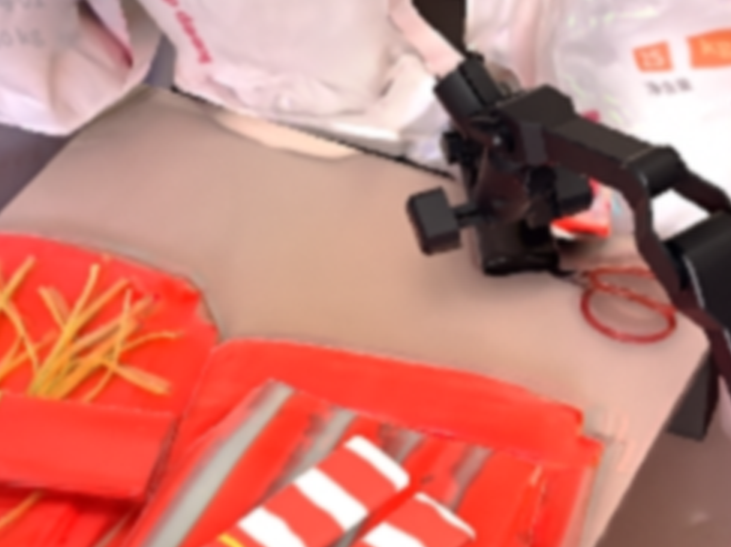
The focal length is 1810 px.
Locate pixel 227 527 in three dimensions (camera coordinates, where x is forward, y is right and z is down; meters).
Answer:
(1.679, -0.126, 0.234)

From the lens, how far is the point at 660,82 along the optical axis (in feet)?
6.474

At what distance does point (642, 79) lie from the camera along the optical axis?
77.81 inches

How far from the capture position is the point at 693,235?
1.488 m

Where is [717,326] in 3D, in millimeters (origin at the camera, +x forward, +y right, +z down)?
(1497, 294, 44)

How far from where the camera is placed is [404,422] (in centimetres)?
177.7

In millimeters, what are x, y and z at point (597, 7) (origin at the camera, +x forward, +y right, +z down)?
(1963, 252, -290)

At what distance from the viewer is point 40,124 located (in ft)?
6.969

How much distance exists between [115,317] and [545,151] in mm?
529

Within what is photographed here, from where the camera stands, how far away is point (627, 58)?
1.968 metres

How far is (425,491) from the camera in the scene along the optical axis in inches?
66.55

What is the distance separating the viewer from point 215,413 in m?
1.813

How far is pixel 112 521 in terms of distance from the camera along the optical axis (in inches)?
69.05

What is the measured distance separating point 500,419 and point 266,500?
248 mm
